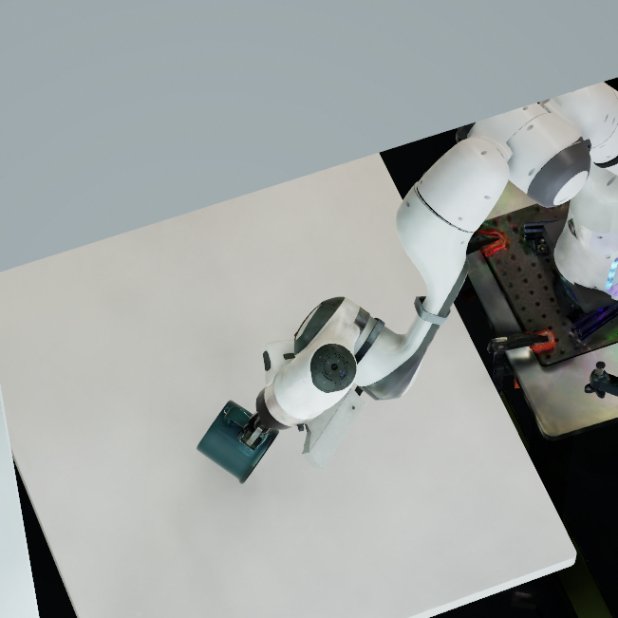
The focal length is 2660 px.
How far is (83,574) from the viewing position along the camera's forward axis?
13.744 feet

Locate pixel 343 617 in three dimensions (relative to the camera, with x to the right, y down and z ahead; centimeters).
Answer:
(5.3, 48.2, 414.8)

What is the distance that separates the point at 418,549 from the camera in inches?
166.11

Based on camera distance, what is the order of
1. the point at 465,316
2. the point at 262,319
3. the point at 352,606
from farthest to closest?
1. the point at 465,316
2. the point at 262,319
3. the point at 352,606

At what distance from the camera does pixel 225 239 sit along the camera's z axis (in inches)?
179.81

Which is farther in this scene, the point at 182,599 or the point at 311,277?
the point at 311,277

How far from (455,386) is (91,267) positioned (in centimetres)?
65.9

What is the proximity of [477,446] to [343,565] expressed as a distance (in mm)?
313

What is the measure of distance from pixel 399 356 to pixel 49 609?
142.0 centimetres

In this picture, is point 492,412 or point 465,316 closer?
point 492,412

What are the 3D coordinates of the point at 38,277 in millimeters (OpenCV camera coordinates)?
(-461, -54, 4520)

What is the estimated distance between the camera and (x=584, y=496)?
525.4cm

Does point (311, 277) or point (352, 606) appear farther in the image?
point (311, 277)

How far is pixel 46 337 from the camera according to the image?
4.449 m

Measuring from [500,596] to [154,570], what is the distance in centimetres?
112.2

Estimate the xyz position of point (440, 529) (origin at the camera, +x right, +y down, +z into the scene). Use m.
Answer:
(0.209, 0.351, 4.240)

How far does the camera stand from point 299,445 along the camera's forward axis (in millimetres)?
4329

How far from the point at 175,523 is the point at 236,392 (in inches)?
10.55

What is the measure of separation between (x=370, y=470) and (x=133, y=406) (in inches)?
16.04

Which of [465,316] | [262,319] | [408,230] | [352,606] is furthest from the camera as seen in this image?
[465,316]

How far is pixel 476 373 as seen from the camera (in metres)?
4.411

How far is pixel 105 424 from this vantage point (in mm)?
4350

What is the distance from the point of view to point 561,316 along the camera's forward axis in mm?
4441
